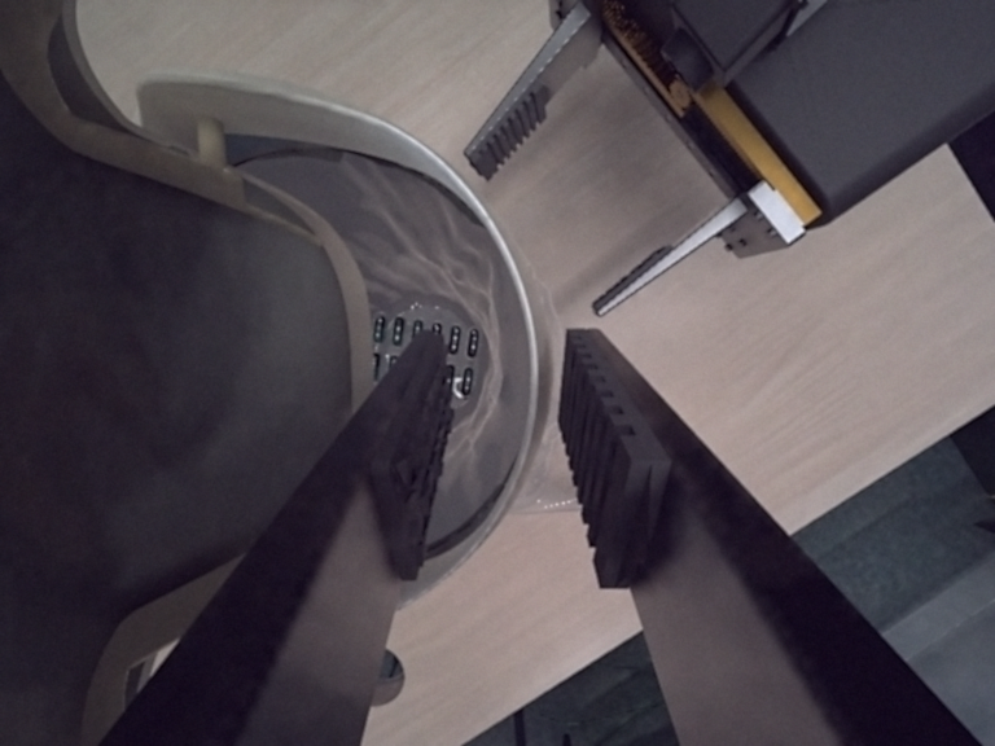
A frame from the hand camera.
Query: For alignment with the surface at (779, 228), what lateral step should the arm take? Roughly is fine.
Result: 10 cm right, approximately.
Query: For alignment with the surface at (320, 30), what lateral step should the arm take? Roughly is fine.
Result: 12 cm left, approximately.
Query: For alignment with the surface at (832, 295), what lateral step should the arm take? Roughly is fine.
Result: 23 cm right, approximately.
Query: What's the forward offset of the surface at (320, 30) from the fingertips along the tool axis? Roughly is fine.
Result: Around 24 cm forward.
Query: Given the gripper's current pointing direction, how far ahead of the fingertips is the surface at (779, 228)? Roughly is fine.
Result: Around 6 cm to go.
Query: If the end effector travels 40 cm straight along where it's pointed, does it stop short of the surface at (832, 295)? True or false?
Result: false
